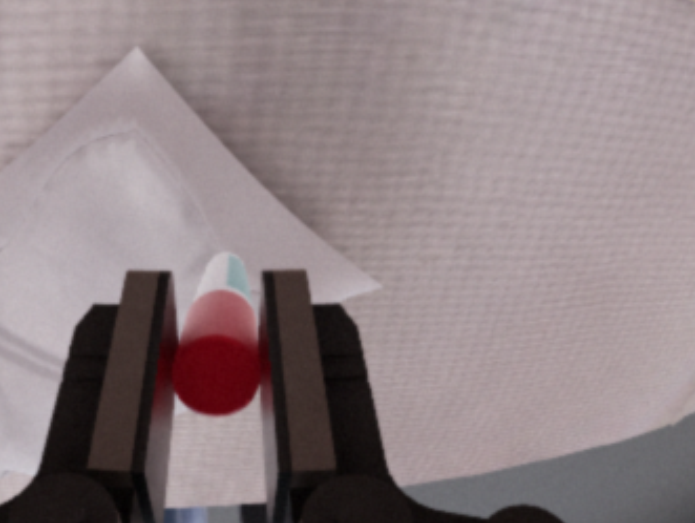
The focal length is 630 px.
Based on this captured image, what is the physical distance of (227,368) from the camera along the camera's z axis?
0.091m

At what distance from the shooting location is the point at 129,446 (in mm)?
68

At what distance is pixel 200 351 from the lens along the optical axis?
90 millimetres

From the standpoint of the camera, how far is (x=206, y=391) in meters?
0.091

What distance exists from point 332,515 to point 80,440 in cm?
3.2

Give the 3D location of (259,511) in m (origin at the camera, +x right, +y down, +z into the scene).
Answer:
(-0.081, 0.255, 0.605)

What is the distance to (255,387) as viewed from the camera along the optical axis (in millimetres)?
92

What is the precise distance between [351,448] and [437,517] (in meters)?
0.014

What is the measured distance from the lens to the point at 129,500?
0.067m

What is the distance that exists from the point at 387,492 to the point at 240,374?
0.108ft

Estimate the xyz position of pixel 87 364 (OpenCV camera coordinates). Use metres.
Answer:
(-0.035, 0.015, 0.081)

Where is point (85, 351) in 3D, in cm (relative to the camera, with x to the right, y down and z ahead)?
(-3.6, 1.3, 8.2)

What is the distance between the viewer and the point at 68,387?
0.077 m

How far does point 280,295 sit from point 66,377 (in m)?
0.032

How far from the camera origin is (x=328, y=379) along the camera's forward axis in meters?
0.085

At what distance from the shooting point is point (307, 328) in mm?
86
